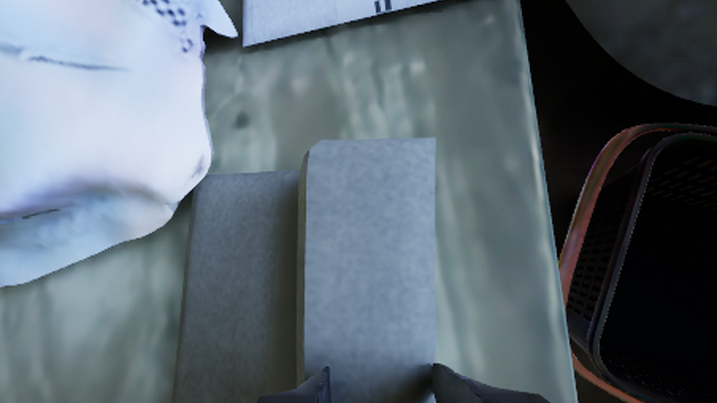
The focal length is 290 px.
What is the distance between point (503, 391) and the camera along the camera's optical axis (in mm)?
56

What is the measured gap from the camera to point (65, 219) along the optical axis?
162 millimetres

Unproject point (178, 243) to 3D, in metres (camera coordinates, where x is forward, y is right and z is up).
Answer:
(0.163, -0.102, -0.024)

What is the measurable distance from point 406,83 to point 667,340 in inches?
20.95

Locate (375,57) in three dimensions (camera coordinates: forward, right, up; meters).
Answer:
(0.155, 0.008, 0.075)

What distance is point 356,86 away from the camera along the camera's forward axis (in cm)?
15.5

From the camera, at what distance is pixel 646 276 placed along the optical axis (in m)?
0.42

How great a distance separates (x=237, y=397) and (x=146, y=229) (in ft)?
0.32

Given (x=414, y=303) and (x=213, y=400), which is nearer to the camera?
(x=414, y=303)

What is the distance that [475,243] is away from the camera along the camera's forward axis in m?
0.13

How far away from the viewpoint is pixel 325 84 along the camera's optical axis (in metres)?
0.16

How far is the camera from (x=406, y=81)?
149 mm

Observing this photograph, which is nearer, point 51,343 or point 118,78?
point 118,78

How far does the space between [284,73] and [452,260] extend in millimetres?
133

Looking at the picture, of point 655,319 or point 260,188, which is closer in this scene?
point 260,188

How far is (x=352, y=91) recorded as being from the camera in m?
0.15

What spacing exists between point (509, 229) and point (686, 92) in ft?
1.47

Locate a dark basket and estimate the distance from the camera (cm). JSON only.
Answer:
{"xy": [671, 292], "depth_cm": 41.4}
